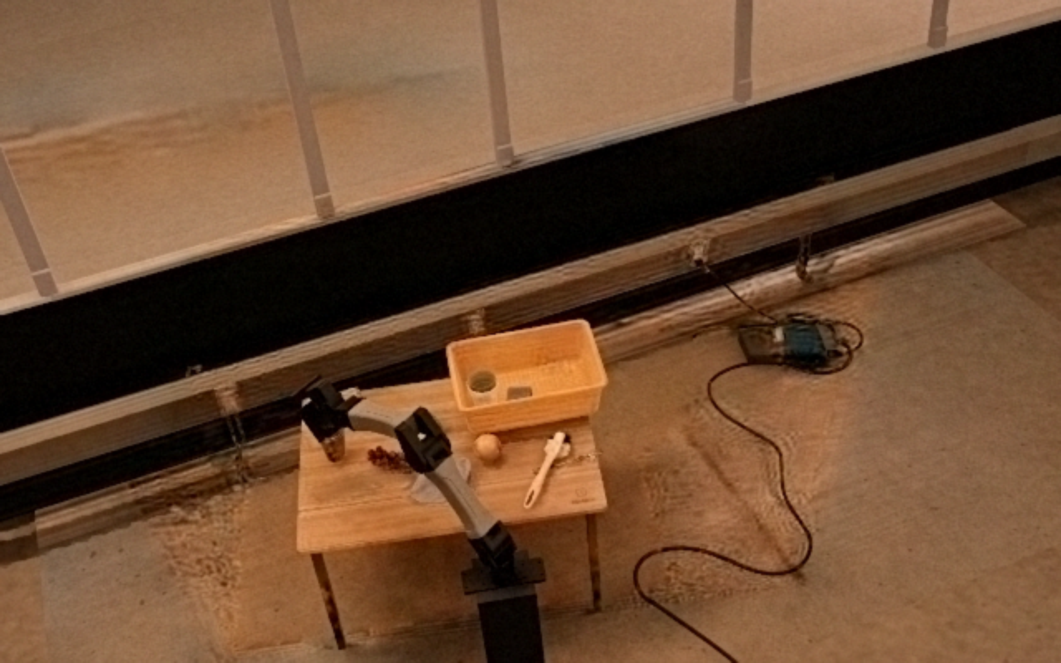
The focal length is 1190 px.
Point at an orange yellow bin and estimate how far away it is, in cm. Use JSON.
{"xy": [569, 393], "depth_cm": 315.5}
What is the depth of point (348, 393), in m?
3.369
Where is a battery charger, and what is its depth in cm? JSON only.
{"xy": [768, 352], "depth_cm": 402.1}
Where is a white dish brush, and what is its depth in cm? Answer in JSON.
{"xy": [561, 445], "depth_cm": 313.7}
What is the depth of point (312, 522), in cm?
302.9
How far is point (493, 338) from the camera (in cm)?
336.9
